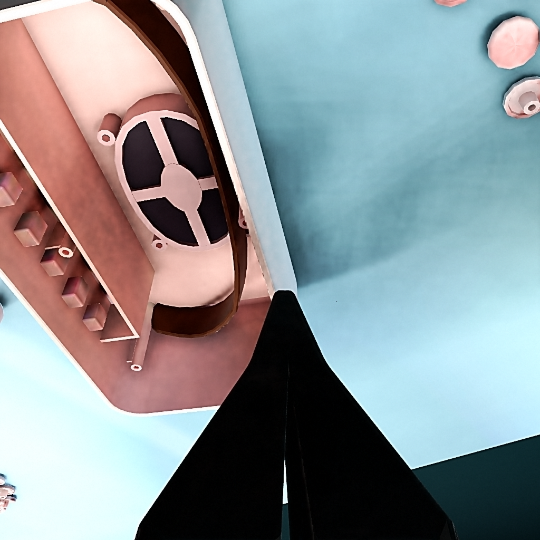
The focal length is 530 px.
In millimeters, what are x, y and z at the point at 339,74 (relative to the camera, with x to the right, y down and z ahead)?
(24, -69, 186)

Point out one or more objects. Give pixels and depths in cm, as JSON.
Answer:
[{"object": "pink disc", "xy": [528, 97], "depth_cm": 18.5}]

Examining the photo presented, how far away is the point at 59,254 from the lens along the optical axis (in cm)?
19.5

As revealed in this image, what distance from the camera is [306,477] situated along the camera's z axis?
0.259 ft

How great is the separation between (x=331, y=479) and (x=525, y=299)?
227mm

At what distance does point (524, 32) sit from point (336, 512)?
0.160 m

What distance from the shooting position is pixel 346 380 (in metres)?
0.324

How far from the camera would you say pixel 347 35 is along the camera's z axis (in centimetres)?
17.7

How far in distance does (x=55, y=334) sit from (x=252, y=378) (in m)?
0.121

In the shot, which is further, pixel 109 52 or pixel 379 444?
pixel 109 52

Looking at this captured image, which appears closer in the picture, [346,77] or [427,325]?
[346,77]

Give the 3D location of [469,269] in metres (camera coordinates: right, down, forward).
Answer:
(0.096, 0.000, 0.255)

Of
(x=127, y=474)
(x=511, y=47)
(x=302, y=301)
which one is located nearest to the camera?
(x=511, y=47)

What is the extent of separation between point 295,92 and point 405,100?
0.133ft

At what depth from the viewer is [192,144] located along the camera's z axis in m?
0.192

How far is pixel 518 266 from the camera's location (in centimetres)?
25.3

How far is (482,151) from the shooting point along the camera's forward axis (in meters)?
0.208

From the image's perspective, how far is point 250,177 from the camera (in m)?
0.165
